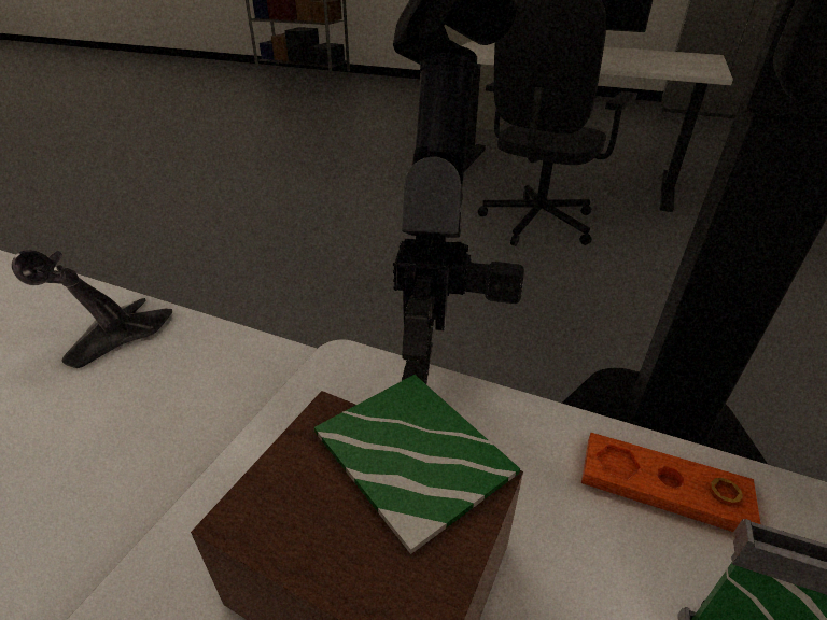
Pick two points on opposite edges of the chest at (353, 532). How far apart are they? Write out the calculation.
Real size ≈ 23.0 cm
Opposite edges: (233, 484), (491, 588)
Size in pixels = √((491 − 233)² + (588 − 484)²) = 278 px
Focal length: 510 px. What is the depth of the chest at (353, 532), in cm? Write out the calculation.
Distance from the camera = focal length × real size / size in pixels = 510 × 23.0 / 278 = 42.2 cm
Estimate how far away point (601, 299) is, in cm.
220.7
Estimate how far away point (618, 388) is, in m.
1.348
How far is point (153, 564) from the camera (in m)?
0.502
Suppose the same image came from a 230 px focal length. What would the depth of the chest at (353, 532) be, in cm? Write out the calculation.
Distance from the camera = focal length × real size / size in pixels = 230 × 23.0 / 278 = 19.0 cm
